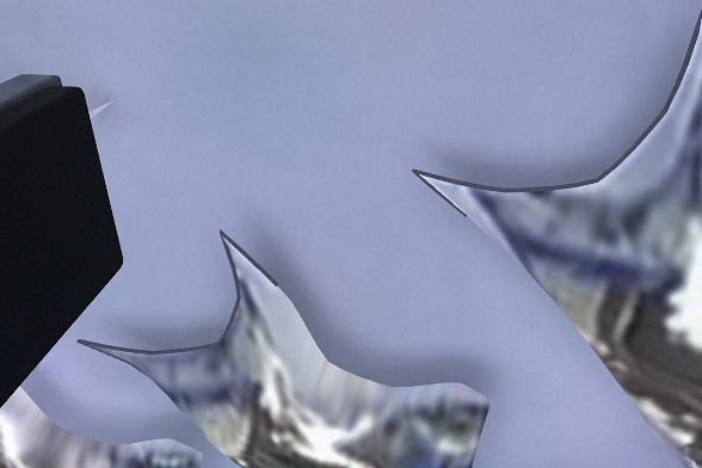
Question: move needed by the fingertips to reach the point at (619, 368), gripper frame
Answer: Move 1.3 inches to the right, 2.4 inches down and 1.6 inches forward.

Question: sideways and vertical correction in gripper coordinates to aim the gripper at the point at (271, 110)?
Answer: In the gripper frame, pointing the fingers straight at the point at (271, 110) calls for a shift of 1.6 inches to the left and 0.6 inches down.

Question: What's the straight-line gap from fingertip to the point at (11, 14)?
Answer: 4.6 inches in a straight line.

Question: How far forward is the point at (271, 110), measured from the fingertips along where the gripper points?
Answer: 2.6 inches from the fingertips.

